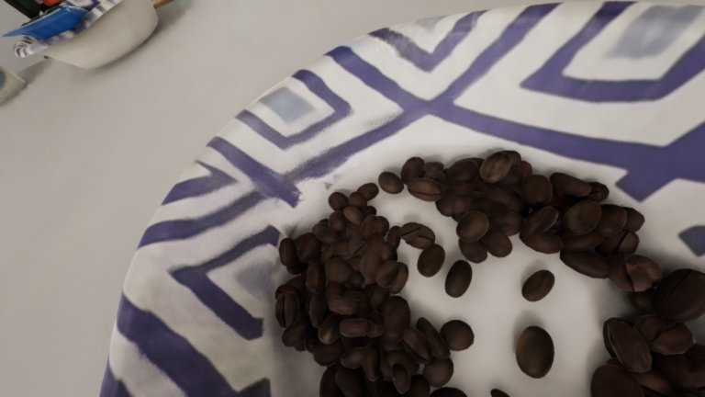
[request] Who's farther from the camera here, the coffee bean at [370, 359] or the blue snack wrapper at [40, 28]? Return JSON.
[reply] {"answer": "blue snack wrapper"}
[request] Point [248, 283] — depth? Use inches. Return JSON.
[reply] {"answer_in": 2.6}
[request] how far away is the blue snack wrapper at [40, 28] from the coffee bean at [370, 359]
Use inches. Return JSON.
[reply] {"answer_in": 13.1}
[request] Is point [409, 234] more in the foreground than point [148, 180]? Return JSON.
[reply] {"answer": true}
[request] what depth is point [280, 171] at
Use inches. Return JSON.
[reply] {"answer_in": 2.9}
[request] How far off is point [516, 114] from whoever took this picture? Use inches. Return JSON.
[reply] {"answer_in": 2.6}
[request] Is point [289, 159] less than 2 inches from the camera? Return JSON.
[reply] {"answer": false}
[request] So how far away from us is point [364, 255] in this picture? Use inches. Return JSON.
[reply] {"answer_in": 2.7}
